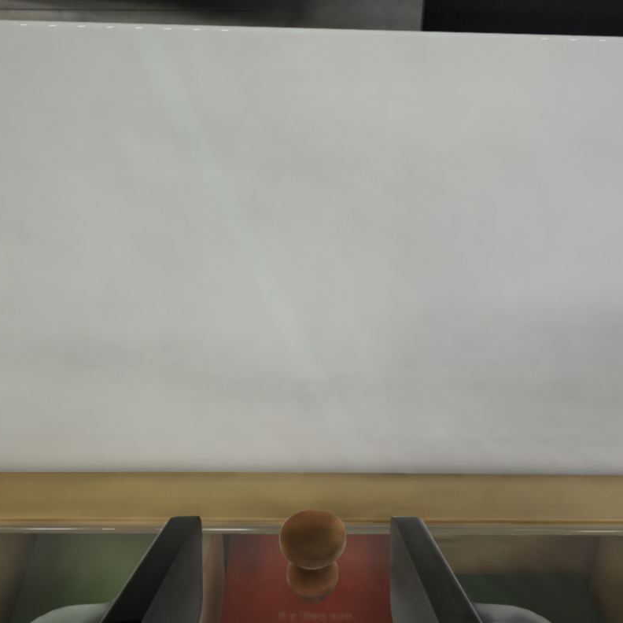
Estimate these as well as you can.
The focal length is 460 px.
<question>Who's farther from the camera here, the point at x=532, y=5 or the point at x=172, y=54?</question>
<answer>The point at x=532, y=5</answer>
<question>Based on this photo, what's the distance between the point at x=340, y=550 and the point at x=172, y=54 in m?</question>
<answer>0.140 m</answer>
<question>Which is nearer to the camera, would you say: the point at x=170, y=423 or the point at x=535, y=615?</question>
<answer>The point at x=535, y=615</answer>
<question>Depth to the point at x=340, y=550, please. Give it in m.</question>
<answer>0.120 m</answer>
